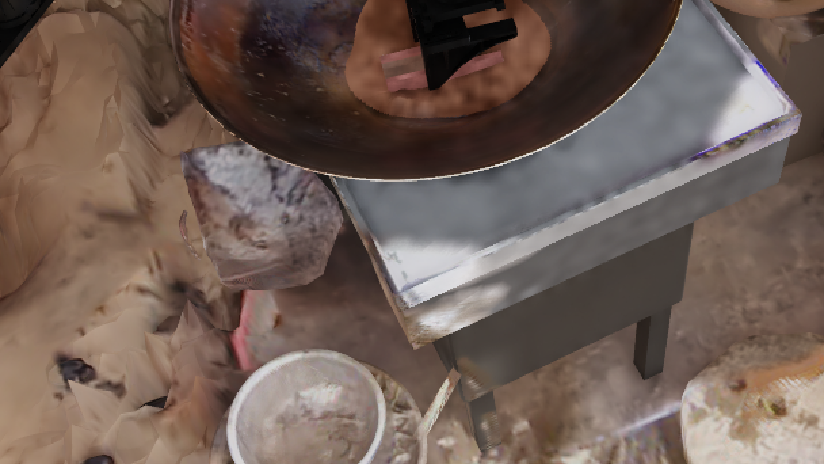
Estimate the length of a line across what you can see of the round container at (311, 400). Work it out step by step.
True size ≈ 19.4 cm
Edge pixels: (228, 423), (385, 423)
Size in the image = 385 - 228 = 157 px
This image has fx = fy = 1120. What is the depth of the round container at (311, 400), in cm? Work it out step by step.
Distance = focal length · true size / size in the image = 1120 · 19.4 / 157 = 138.4 cm
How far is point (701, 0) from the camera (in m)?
1.210
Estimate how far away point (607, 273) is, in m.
1.423
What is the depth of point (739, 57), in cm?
117.7
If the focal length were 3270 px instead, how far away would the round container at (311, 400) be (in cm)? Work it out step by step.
Distance = focal length · true size / size in the image = 3270 · 19.4 / 157 = 404.1 cm
